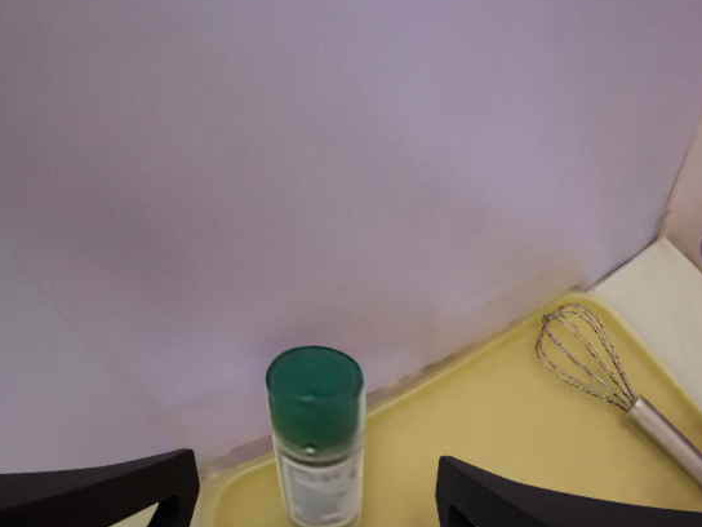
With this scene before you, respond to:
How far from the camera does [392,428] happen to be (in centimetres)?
21.1

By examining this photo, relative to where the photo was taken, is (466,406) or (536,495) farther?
(466,406)

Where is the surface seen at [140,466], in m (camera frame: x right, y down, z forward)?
(-0.044, 0.043, 0.069)

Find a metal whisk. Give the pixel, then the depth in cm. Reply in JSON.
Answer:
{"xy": [671, 446], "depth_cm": 17.2}

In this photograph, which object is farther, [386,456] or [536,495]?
[386,456]

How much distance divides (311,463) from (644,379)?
0.233 metres

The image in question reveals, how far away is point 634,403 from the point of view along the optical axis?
0.192m

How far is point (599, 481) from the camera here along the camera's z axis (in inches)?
7.06

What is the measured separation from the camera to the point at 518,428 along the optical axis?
20.8 cm

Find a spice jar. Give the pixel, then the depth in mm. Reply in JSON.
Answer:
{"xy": [315, 505], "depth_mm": 149}

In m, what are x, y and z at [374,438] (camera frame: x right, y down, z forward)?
(0.013, 0.097, 0.208)

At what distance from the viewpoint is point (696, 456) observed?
0.533ft

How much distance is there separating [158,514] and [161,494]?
0.040ft

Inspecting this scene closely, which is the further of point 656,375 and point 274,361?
point 656,375

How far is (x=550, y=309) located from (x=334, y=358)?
176 millimetres

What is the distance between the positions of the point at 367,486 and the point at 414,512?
1.14 inches

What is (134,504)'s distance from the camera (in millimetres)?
63

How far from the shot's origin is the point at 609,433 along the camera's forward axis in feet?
0.651

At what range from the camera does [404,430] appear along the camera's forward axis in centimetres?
21.0
